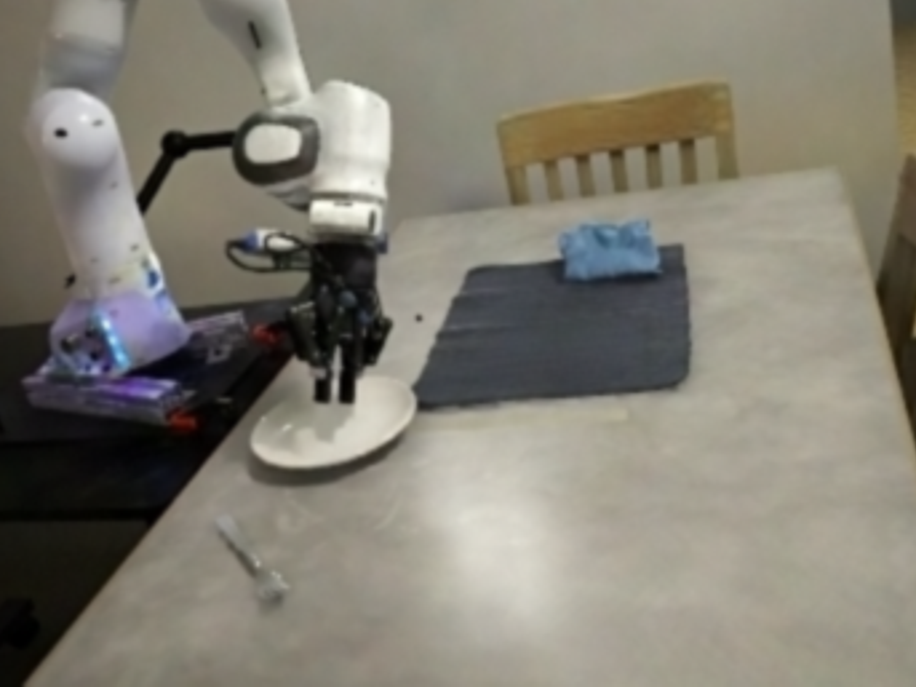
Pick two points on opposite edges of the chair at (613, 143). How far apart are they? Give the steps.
True size ≈ 41.8 cm
Edge pixels: (502, 159), (734, 126)
Size in the image = √((734 - 502)² + (159 - 126)²) = 234 px
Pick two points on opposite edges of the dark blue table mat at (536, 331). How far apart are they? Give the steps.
True size ≈ 32.9 cm
Edge pixels: (435, 343), (688, 314)
Size in the image = √((688 - 435)² + (343 - 314)²) = 255 px
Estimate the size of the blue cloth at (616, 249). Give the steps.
True size ≈ 12.8 cm
Edge pixels: (561, 255), (654, 245)
Size in the image = √((654 - 561)² + (255 - 245)²) = 94 px
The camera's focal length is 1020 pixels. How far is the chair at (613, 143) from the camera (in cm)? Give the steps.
Depth = focal length · true size / size in the image = 1020 · 41.8 / 234 = 182.2 cm
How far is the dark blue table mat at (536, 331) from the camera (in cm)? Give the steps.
Depth = focal length · true size / size in the image = 1020 · 32.9 / 255 = 131.6 cm
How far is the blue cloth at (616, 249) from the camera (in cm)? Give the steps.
Depth = focal length · true size / size in the image = 1020 · 12.8 / 94 = 138.9 cm
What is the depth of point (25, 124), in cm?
136.5
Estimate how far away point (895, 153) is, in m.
2.425
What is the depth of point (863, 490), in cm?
89.2
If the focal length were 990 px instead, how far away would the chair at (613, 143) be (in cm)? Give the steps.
Depth = focal length · true size / size in the image = 990 · 41.8 / 234 = 176.8 cm
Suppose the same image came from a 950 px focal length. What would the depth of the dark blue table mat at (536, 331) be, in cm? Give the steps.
Depth = focal length · true size / size in the image = 950 · 32.9 / 255 = 122.6 cm
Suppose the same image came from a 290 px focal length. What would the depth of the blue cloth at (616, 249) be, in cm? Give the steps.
Depth = focal length · true size / size in the image = 290 · 12.8 / 94 = 39.5 cm
